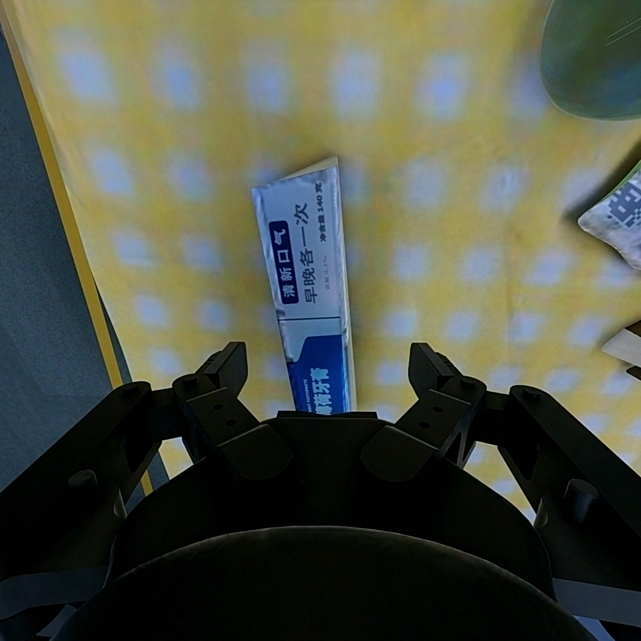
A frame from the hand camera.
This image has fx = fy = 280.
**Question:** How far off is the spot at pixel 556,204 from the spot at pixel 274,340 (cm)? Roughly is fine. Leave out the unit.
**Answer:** 25

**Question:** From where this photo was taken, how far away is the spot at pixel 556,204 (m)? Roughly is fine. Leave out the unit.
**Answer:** 0.21

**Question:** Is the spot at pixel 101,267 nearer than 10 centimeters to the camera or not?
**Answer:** Nope

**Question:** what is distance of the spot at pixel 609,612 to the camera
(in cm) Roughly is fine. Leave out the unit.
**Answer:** 5

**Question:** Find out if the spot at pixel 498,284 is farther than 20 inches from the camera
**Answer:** Nope

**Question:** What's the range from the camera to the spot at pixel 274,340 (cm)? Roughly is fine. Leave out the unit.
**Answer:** 27

